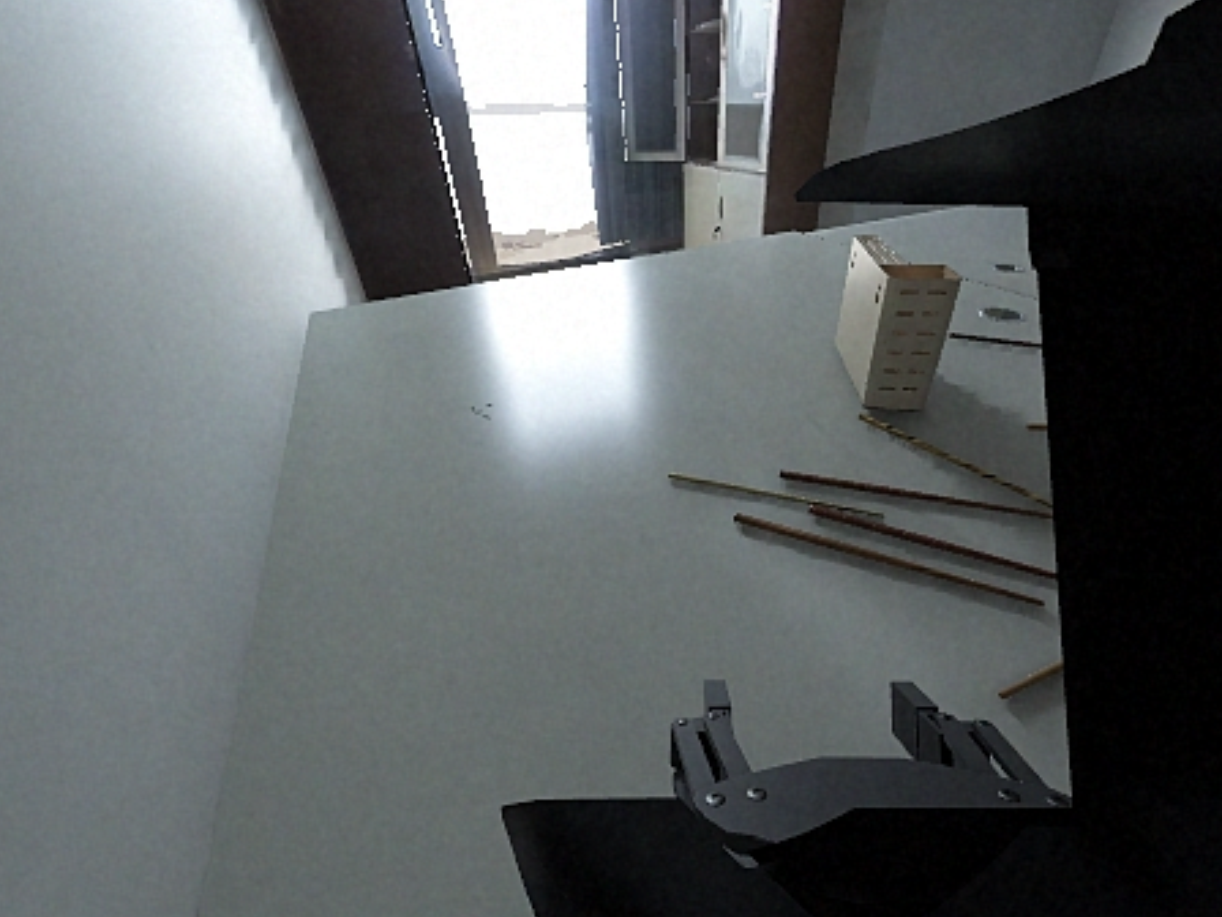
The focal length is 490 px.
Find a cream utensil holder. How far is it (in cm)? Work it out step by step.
Pixel: (893, 312)
Endpoints: (871, 406), (906, 264)
Span in pixels = √((906 − 871)² + (406 − 264)²) = 146 px
Actual span ≈ 16.7 cm
Depth = focal length × actual span / span in pixels = 490 × 16.7 / 146 = 56.0 cm
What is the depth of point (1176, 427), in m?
0.013
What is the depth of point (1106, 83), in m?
0.012
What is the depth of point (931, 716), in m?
0.163
